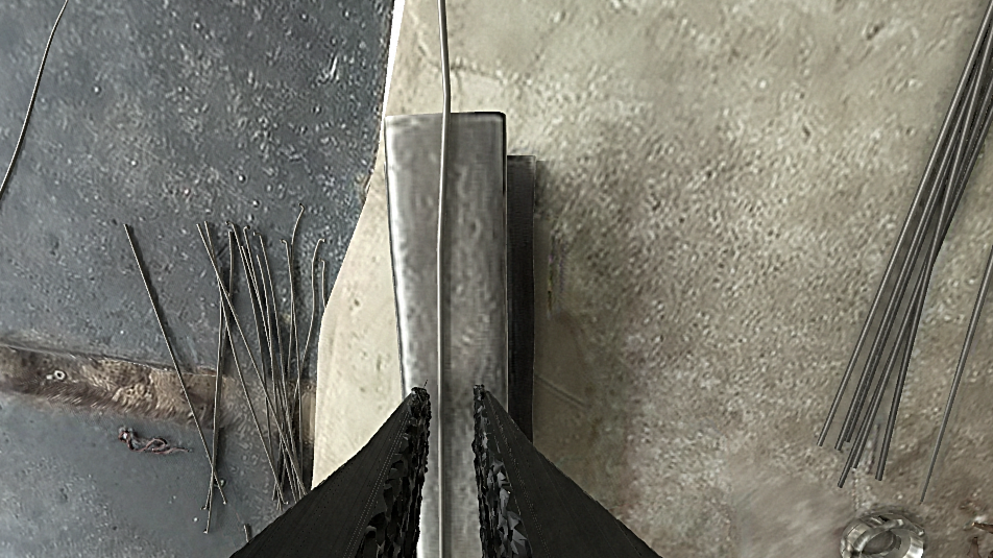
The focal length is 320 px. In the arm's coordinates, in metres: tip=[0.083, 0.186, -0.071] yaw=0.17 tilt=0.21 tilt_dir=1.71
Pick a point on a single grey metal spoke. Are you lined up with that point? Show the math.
Single grey metal spoke: pixel (440, 235)
Where the gripper would land: (451, 396)
Gap right in the picture ~ -0.004 m
Gap up in the picture ~ 0.050 m
Picture right, in the arm's axes = (cos(yaw), sin(yaw)) = (cos(0.17), sin(0.17)) = (0.986, 0.169)
Picture up, in the arm's axes = (-sin(yaw), cos(yaw)) = (-0.169, 0.986)
Move = gap right * picture right + gap up * picture up = -0.004 * (0.986, 0.169) + 0.050 * (-0.169, 0.986) = (-0.012, 0.049) m
New position = tip + move = (0.083, 0.186) + (-0.012, 0.049) = (0.071, 0.235) m
Distance to move = sqrt((-0.012)**2 + 0.049**2) = 0.050 m
Lined up (within 0.02 m)? 0.050 >= 0.02, so no
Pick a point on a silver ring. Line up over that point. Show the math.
Silver ring: pixel (901, 548)
Where the gripper would land: (451, 396)
Gap right in the picture ~ 0.238 m
Gap up in the picture ~ -0.113 m
Picture right, in the arm's axes = (cos(yaw), sin(yaw)) = (cos(0.17), sin(0.17)) = (0.986, 0.169)
Picture up, in the arm's axes = (-sin(yaw), cos(yaw)) = (-0.169, 0.986)
Move = gap right * picture right + gap up * picture up = 0.238 * (0.986, 0.169) + (-0.113) * (-0.169, 0.986) = (0.254, -0.071) m
New position = tip + move = (0.083, 0.186) + (0.254, -0.071) = (0.337, 0.115) m
Distance to move = sqrt(0.254**2 + (-0.071)**2) = 0.264 m
Lined up before the move (within 0.02 m)? 0.264 >= 0.02, so no
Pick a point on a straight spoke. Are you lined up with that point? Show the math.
Straight spoke: pixel (905, 363)
Where the gripper would land: (451, 396)
Gap right in the picture ~ 0.211 m
Gap up in the picture ~ -0.008 m, after correcting for the viewing angle (in raw pixels, the point is above the landing spot)
Picture right, in the arm's axes = (cos(yaw), sin(yaw)) = (cos(0.17), sin(0.17)) = (0.986, 0.169)
Picture up, in the arm's axes = (-sin(yaw), cos(yaw)) = (-0.169, 0.986)
Move = gap right * picture right + gap up * picture up = 0.211 * (0.986, 0.169) + (-0.008) * (-0.169, 0.986) = (0.209, 0.028) m
New position = tip + move = (0.083, 0.186) + (0.209, 0.028) = (0.292, 0.214) m
Distance to move = sqrt(0.209**2 + 0.028**2) = 0.211 m
Lined up (within 0.02 m)? 0.211 >= 0.02, so no
